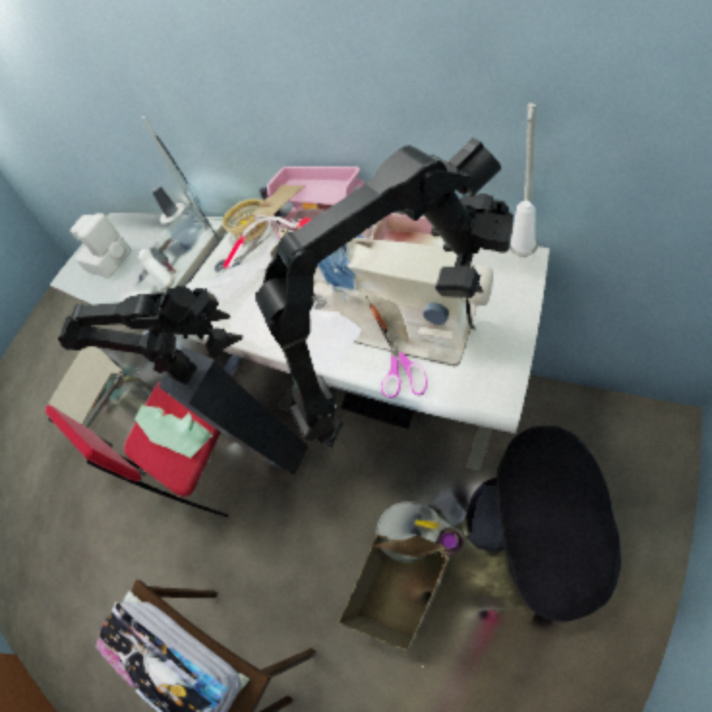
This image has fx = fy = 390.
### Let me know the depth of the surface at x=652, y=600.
92.0 cm

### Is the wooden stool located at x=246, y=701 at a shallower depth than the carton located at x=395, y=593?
yes

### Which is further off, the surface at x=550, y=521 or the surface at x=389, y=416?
the surface at x=389, y=416

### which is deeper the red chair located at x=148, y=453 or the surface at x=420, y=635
the red chair located at x=148, y=453

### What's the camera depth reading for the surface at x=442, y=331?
78.3 cm

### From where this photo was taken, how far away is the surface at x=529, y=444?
113.9 cm

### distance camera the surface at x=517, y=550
99.5 cm

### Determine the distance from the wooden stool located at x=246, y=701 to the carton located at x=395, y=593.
65.5 cm

